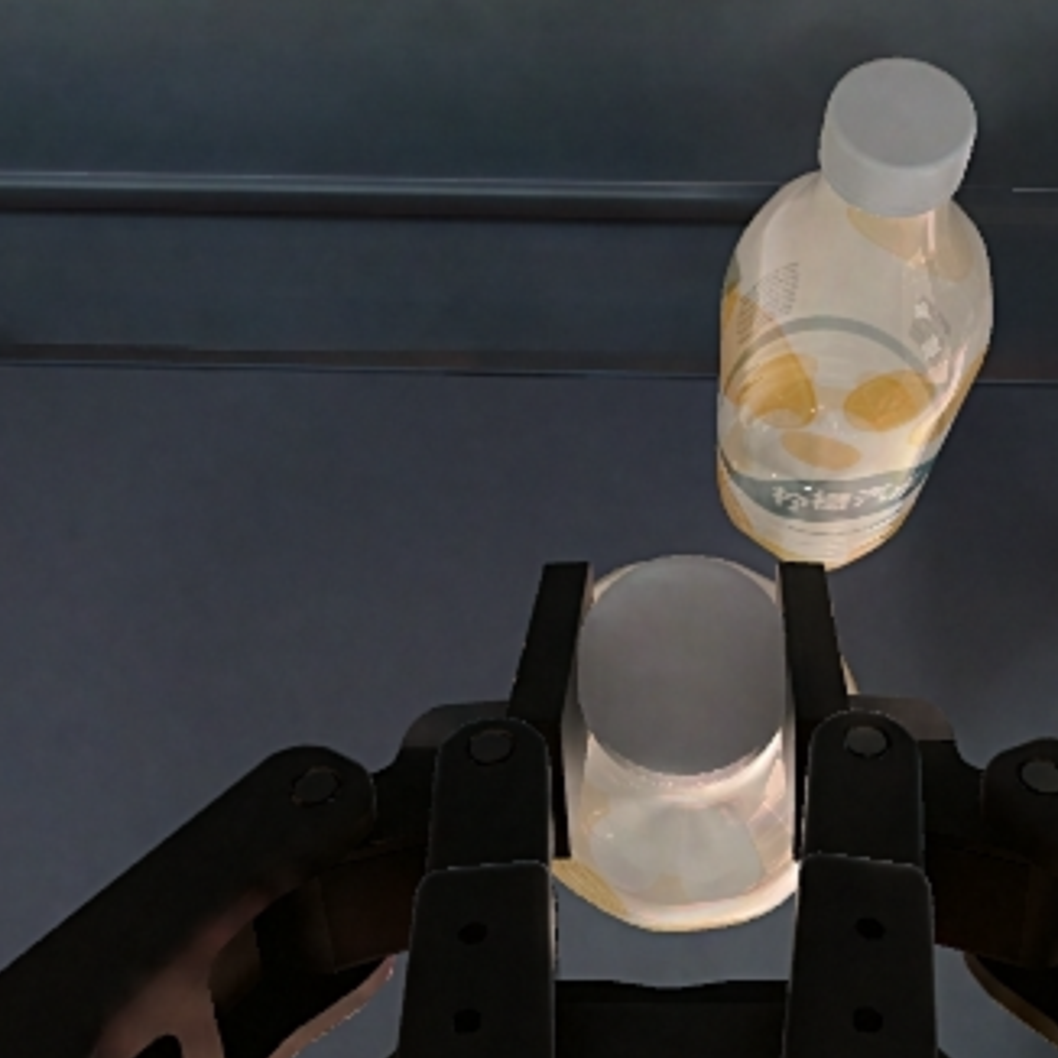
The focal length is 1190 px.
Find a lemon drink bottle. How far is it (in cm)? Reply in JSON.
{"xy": [851, 277], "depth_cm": 25.9}
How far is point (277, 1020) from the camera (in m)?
0.12
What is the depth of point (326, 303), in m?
0.42
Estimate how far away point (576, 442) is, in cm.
42.7
